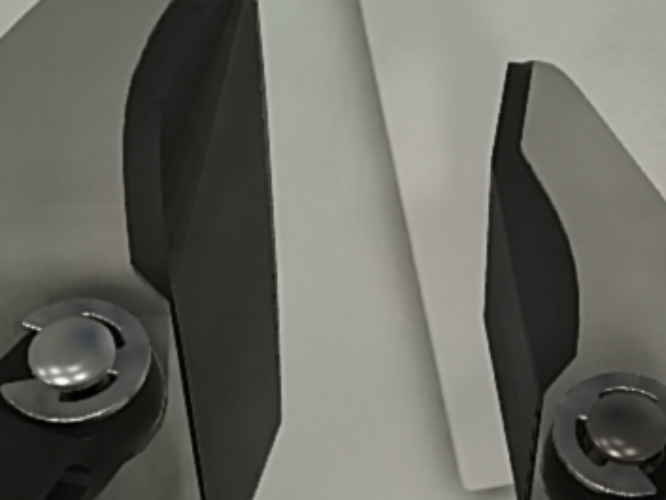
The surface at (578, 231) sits 10.6 centimetres from the camera.
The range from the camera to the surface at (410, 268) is 28.5 centimetres.
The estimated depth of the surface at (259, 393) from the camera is 12.8 centimetres.
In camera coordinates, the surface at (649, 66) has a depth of 26.3 centimetres.
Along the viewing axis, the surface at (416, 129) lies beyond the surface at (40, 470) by 19.6 centimetres.
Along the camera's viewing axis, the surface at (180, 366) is 9.7 centimetres out.
